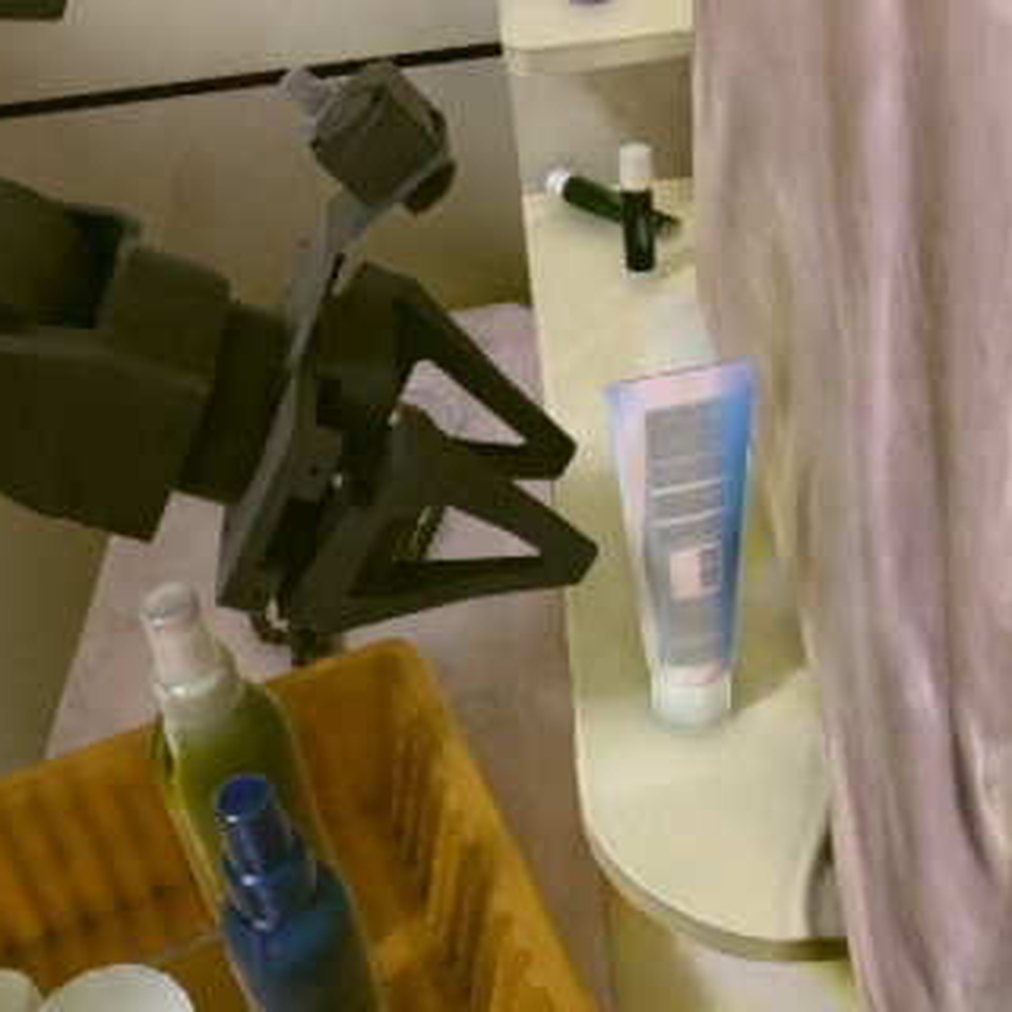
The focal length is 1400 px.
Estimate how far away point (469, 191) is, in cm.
103.3
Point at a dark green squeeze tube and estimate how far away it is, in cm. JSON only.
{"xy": [586, 191], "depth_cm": 76.1}
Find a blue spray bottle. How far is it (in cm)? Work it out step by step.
Pixel: (286, 925)
Opposite edges: (224, 951), (357, 910)
Span in pixels = sqrt((357 - 224)^2 + (951 - 910)^2) = 139 px
Actual span: about 4.2 cm
Distance = focal length * actual span / span in pixels = 1400 * 4.2 / 139 = 42.3 cm
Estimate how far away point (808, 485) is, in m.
0.453
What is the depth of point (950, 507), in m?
0.266
